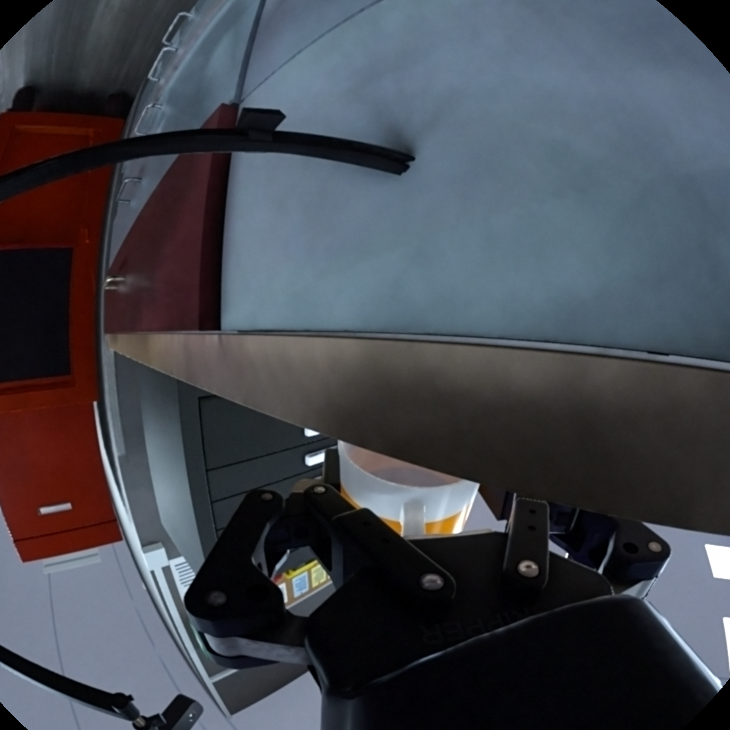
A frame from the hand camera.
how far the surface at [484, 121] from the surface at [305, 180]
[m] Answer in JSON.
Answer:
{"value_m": 0.075}
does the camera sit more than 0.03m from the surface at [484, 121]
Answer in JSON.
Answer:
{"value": true}
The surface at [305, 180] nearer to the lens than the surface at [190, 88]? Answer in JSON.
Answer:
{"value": true}
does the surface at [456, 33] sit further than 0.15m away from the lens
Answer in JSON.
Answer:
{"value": false}
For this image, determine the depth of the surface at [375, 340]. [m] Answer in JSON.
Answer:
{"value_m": 0.099}
